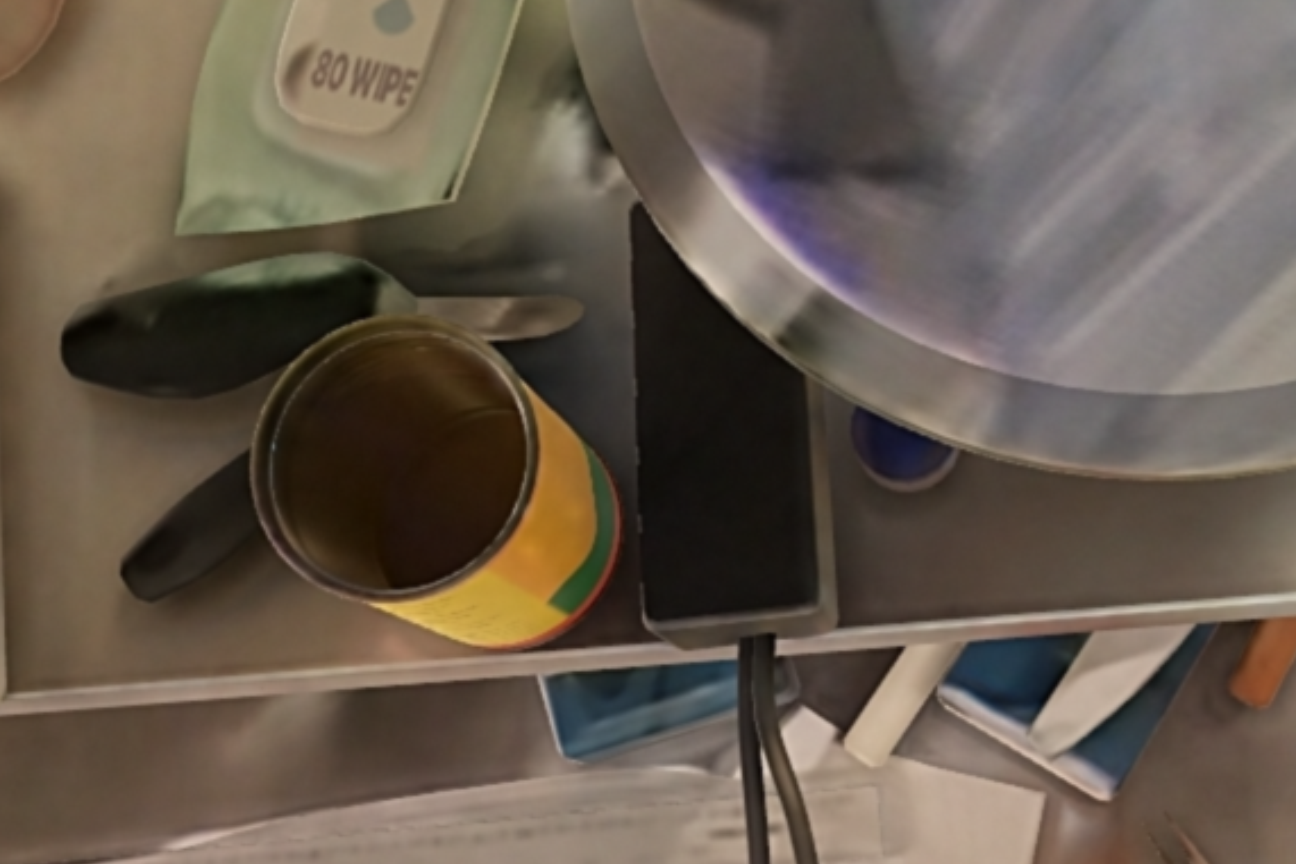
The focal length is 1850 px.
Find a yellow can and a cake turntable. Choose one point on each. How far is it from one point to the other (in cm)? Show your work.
Yellow can: pixel (386, 459), depth ≈ 55.8 cm
Cake turntable: pixel (1269, 17), depth ≈ 45.2 cm
Difference across the image ≈ 26.1 cm
Depth difference = 55.8 - 45.2 = 10.6 cm
Total distance = √(difference across the image² + depth difference²) = √(26.1² + 10.6²) = 28.2 cm
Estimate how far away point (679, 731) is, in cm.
83.3
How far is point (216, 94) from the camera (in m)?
0.597
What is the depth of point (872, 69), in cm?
46.4
